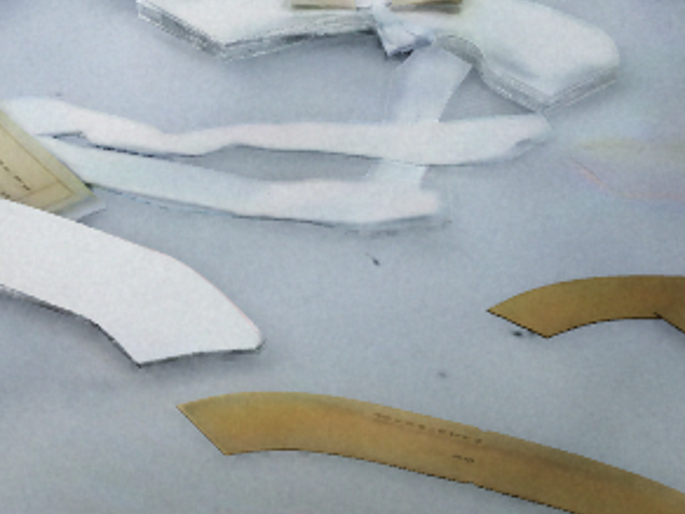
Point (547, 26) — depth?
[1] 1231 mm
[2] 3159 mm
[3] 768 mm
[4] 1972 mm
3
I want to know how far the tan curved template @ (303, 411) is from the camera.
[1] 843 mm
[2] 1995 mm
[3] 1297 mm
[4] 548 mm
4
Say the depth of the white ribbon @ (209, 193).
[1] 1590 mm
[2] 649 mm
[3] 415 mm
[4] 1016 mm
2
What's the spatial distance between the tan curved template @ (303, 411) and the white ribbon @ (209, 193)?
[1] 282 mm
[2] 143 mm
2
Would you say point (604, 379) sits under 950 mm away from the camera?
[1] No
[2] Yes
2
